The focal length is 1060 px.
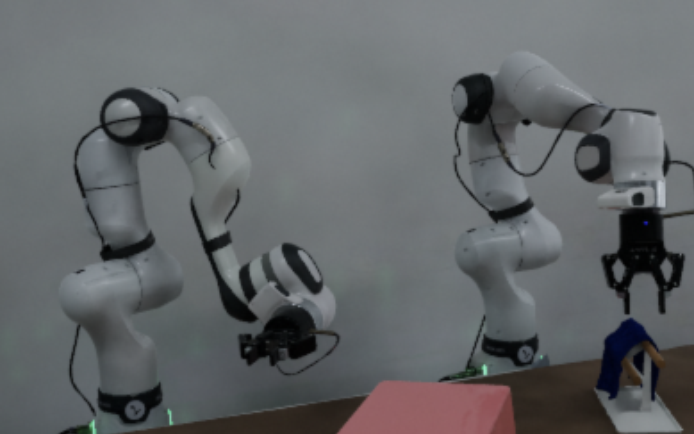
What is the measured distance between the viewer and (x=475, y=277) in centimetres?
224.1

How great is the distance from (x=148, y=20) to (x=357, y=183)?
630mm

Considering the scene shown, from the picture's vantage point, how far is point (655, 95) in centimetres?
282.9

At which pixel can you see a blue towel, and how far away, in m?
(627, 342), 1.884 m

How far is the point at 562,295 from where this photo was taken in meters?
2.824

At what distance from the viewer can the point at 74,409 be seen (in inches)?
97.35

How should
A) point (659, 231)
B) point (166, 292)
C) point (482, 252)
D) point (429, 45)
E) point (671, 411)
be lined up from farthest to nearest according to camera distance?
point (429, 45), point (482, 252), point (166, 292), point (671, 411), point (659, 231)

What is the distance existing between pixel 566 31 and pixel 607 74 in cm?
16.8

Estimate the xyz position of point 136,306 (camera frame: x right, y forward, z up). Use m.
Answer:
(-0.393, 2.006, -0.166)

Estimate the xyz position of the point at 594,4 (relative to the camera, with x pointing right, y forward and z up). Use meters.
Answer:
(0.652, 2.737, 0.558)

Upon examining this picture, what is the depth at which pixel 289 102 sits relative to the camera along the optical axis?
2527 millimetres

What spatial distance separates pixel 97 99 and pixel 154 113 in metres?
0.544

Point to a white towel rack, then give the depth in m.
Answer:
[630, 417], 1.864 m

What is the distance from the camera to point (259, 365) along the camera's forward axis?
8.507ft

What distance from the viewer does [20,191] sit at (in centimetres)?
237.1

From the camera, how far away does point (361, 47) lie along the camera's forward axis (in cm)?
256.1

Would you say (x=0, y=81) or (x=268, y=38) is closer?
(x=0, y=81)

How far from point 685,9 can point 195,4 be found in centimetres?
133.1

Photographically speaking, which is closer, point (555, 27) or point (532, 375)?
point (532, 375)
